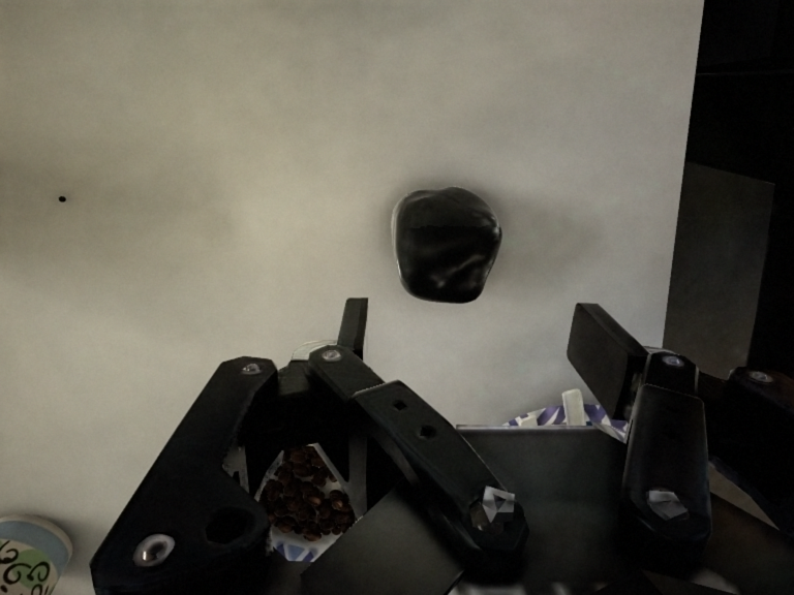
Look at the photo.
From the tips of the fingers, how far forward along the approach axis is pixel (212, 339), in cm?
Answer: approx. 10.6cm
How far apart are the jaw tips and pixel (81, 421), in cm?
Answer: approx. 28.3cm
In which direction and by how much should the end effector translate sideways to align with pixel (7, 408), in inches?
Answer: 10.8in to the left
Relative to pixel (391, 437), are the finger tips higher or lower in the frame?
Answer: higher
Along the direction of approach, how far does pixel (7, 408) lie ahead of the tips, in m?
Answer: approx. 0.108m
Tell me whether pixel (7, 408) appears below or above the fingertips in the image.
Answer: below
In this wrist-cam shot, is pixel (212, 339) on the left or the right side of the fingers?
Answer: left
